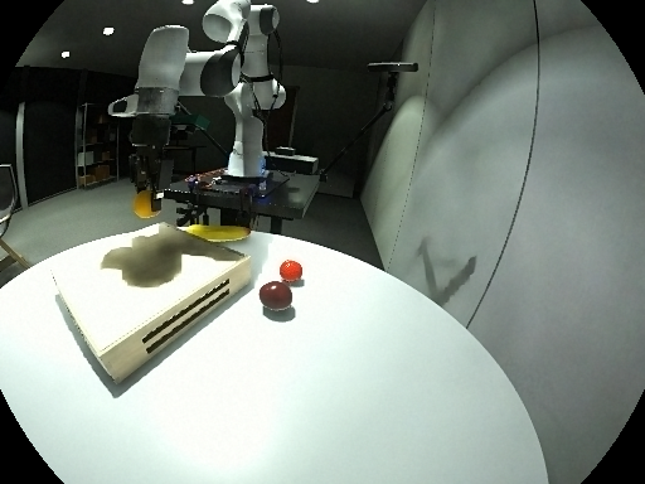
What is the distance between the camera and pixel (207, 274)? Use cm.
Maybe 34.8cm.

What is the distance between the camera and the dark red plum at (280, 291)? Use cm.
Maybe 35.6cm.

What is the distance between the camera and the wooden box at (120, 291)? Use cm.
Maybe 25.7cm.

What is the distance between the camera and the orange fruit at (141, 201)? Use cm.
Maybe 35.9cm.

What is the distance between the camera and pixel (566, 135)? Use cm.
Maybe 36.5cm.

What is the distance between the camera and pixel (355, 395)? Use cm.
Maybe 25.2cm.

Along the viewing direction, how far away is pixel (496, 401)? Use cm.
That's 23.1cm.

